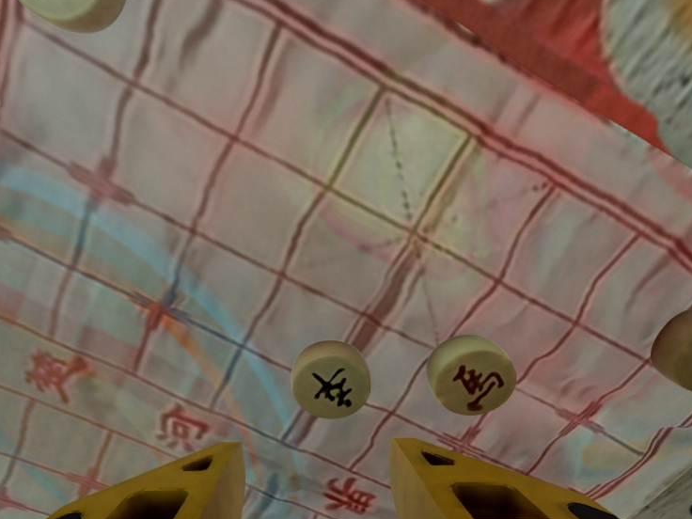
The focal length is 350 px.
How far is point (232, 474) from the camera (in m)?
0.076
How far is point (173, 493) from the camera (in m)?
0.064
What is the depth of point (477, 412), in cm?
11.4
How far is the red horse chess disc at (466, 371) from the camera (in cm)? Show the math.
Actual span ≈ 2.7 cm
Endpoints: (439, 344), (500, 405)
Apparent span = sqrt((500 - 439)^2 + (405 - 344)^2) = 86 px
Distance from the camera = focal length * actual span / apparent span = 350 * 2.7 / 86 = 11.0 cm
